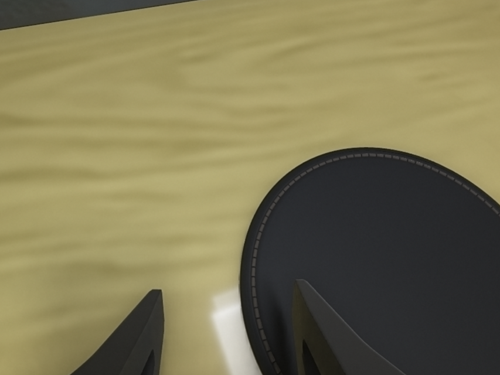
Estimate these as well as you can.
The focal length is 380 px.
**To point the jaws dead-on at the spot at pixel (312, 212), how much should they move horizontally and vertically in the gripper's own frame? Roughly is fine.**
Move 0.03 m right and 0.00 m up.

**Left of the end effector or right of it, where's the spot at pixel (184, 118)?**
Confirmed: left.

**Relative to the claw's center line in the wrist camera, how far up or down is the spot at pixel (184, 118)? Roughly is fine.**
Around 0.03 m up, I think.

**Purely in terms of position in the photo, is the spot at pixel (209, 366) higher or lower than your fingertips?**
In the photo, the spot at pixel (209, 366) appears lower than the fingertips.

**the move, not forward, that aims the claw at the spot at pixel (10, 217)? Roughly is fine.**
You'd go 0.08 m left and 0.00 m up.

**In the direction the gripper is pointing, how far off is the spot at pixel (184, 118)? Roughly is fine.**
Around 0.08 m to go.

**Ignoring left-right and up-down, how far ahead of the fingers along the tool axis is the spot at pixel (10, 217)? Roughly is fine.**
Roughly 0.04 m.

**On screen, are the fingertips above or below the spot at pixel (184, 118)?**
In the image, the fingertips are below the spot at pixel (184, 118).

